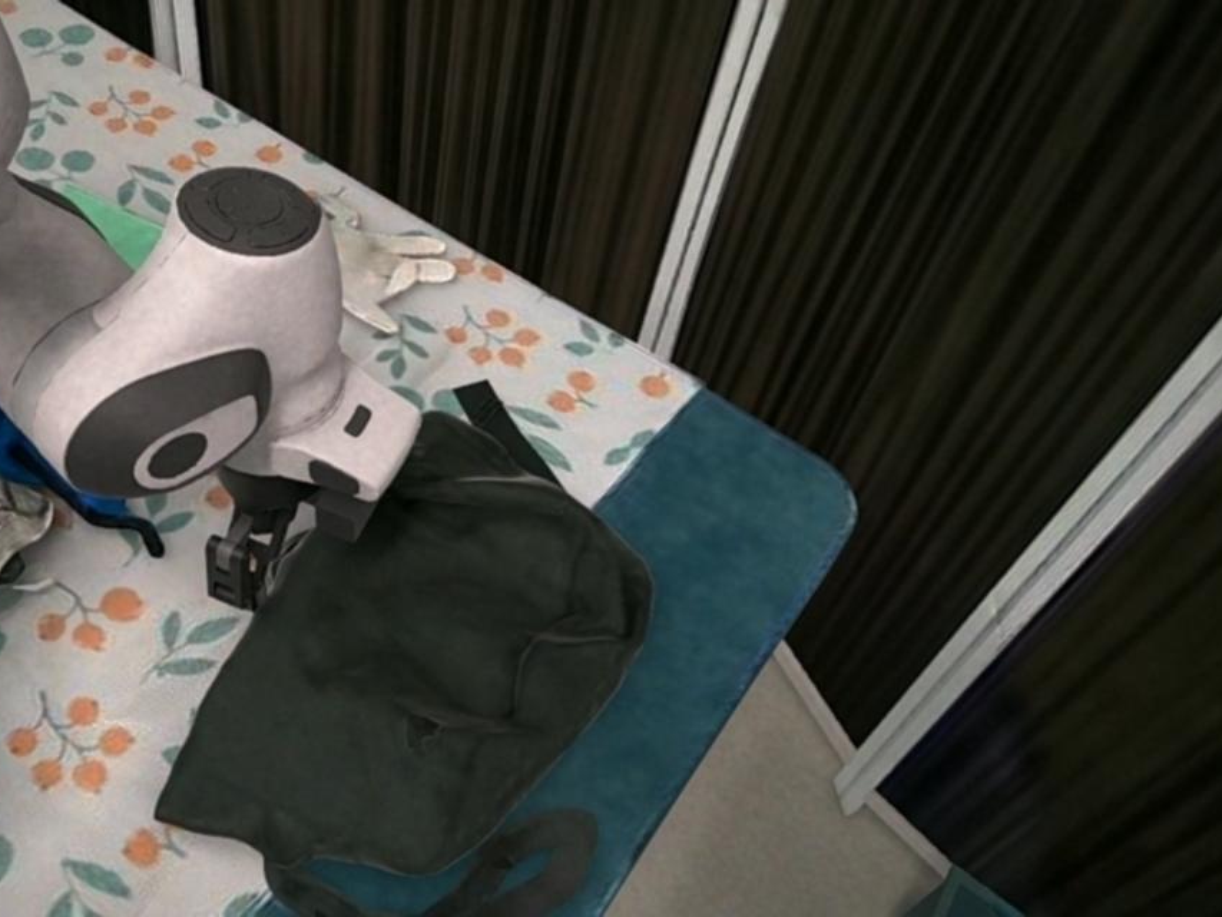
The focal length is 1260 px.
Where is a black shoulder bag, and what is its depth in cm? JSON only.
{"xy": [444, 717], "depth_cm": 82.2}
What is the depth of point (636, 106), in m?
1.501
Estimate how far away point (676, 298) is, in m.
1.704
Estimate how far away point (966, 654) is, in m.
1.345
